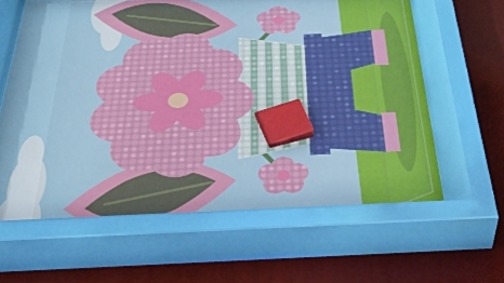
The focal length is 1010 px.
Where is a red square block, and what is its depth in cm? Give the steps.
Pixel: (282, 131)
Opposite edges: (261, 131), (308, 116)
Apparent size = sqrt((308 - 261)^2 + (131 - 116)^2) = 49 px
Physical size: about 1.8 cm
Distance from the camera = focal length * physical size / apparent size = 1010 * 1.8 / 49 = 37.1 cm
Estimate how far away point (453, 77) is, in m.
0.36
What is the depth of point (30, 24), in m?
0.40
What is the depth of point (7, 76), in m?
0.38
